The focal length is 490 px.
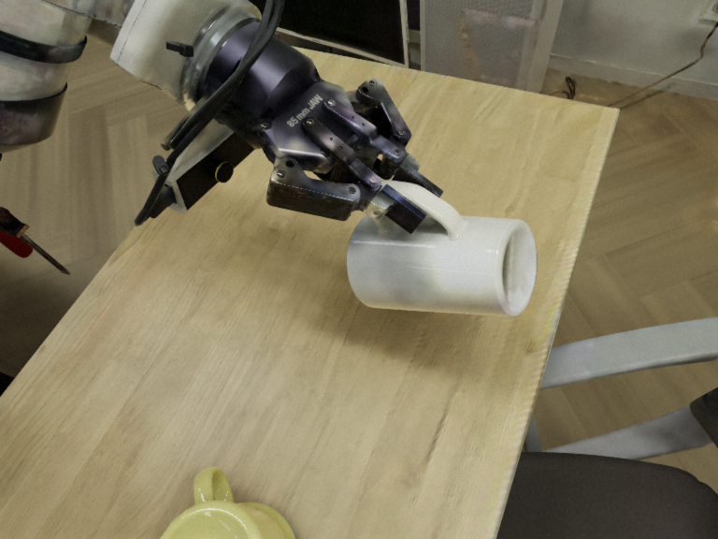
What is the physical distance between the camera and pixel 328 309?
530mm

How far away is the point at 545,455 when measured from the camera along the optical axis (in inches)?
24.93

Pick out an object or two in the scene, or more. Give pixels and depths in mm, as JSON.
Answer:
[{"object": "white cup", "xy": [415, 271], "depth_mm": 355}]

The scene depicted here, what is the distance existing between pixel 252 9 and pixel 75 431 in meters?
0.434

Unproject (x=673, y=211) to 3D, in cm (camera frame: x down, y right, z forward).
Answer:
(-15.4, 84.4, 131.2)

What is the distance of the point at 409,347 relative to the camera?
0.496 m

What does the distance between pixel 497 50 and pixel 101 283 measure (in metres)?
1.180

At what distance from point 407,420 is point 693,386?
94.0 centimetres

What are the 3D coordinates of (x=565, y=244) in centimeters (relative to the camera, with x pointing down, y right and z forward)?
(-2.7, 22.5, 53.4)

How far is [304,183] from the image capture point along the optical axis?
0.313 meters

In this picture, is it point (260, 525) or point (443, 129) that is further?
point (443, 129)

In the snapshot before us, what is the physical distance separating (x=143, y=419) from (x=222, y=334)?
11.2cm

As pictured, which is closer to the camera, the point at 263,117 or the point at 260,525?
the point at 263,117

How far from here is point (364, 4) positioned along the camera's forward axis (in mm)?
1468

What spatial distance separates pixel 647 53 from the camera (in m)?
1.476

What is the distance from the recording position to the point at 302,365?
501mm

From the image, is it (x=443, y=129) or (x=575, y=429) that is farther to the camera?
(x=575, y=429)

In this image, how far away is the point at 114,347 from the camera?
539 millimetres
